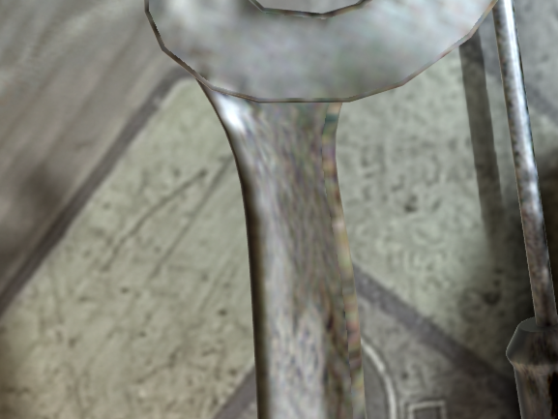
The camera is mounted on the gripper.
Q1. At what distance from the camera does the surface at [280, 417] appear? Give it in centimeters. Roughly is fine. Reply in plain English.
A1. The camera is 9 cm from the surface at [280, 417].

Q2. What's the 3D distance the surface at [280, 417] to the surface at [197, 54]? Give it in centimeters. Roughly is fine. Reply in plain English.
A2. Best guess: 3 cm.

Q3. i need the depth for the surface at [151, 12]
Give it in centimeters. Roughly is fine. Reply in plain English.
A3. The camera is 8 cm from the surface at [151, 12].

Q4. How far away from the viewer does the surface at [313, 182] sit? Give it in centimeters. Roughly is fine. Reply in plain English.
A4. Around 9 cm.

